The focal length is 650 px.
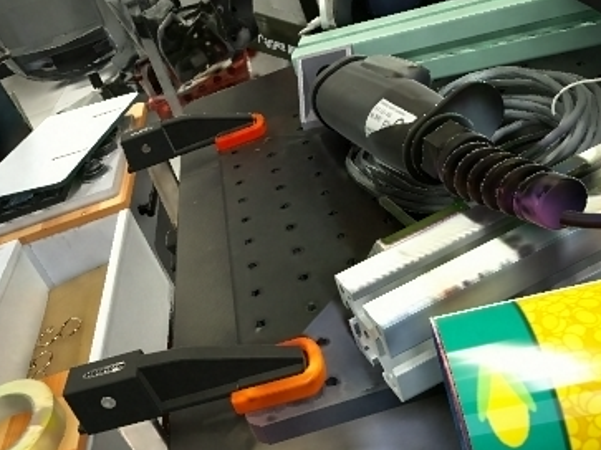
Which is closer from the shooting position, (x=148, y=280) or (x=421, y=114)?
(x=421, y=114)

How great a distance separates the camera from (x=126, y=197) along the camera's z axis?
0.891 metres

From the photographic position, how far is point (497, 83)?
1.371 ft

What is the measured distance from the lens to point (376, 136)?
0.328 metres

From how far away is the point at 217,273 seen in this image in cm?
37.8

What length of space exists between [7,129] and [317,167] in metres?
0.909

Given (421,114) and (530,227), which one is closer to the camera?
(530,227)

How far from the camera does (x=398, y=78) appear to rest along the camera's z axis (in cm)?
35.7

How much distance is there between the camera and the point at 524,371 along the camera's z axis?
7.11 inches

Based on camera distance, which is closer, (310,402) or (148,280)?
(310,402)

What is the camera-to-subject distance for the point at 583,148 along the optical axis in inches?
12.82

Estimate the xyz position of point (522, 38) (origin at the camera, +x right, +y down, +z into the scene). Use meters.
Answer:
(0.145, -0.121, 0.453)

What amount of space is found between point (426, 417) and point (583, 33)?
0.304 meters

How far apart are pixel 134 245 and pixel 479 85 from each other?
2.130 ft

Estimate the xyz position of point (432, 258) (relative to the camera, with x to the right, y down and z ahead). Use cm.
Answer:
(5.0, 1.3, 25.2)

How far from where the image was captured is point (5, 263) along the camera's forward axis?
830 mm
